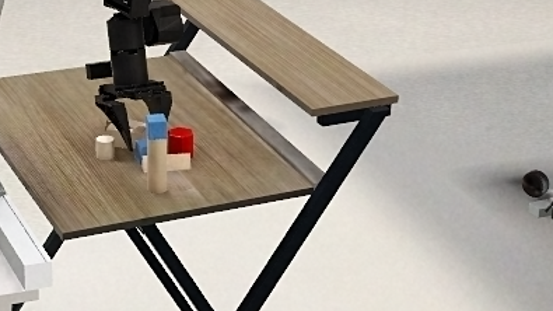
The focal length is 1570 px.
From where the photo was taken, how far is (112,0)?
248.6cm

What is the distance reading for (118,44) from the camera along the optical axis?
2.47 metres

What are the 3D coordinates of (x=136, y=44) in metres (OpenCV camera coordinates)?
(-0.220, -0.175, 2.469)

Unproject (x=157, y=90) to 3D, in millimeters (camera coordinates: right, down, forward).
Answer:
(-187, -103, 2474)

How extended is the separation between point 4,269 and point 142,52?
44.3 centimetres

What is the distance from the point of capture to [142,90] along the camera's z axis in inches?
96.75

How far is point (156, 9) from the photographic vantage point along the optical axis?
2.48 metres

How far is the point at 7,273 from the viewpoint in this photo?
2.23m

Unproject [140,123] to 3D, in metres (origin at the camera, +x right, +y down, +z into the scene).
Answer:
(-0.225, -0.052, 2.599)

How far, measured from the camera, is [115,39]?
2.47 m

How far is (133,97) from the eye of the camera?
2.46 meters

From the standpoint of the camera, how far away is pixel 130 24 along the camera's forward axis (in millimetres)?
2461

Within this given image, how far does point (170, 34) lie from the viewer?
251.0 centimetres
